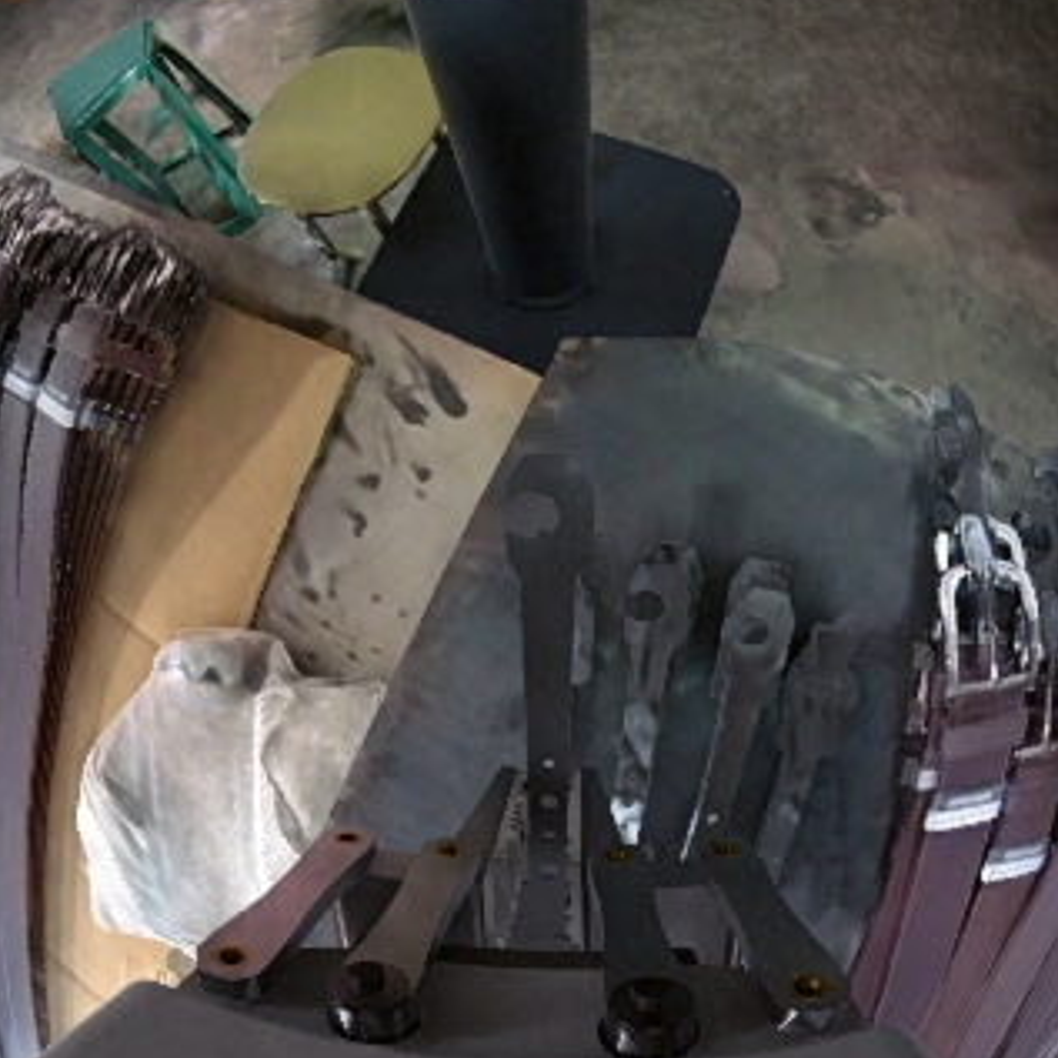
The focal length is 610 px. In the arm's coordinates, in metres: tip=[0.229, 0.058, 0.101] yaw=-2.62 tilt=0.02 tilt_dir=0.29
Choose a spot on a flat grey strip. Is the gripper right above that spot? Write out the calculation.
Flat grey strip: at (752, 672)
Where the gripper would land: (562, 731)
Gap right in the image ≈ 0.075 m
Gap up in the image ≈ 0.024 m
Image right, in the arm's axes = (cos(yaw), sin(yaw)) = (cos(-2.62), sin(-2.62)) = (-0.867, -0.498)
Image up, in the arm's axes = (-sin(yaw), cos(yaw)) = (0.498, -0.867)
Move = gap right * image right + gap up * image up = 0.075 * (-0.867, -0.498) + 0.024 * (0.498, -0.867) = (-0.053, -0.058) m
New position = tip + move = (0.229, 0.058) + (-0.053, -0.058) = (0.176, 0.000) m
Length of the move = sqrt((-0.053)^2 + (-0.058)^2) = 0.079 m
Lined up (within 0.02 m)? 0.079 >= 0.02, so no
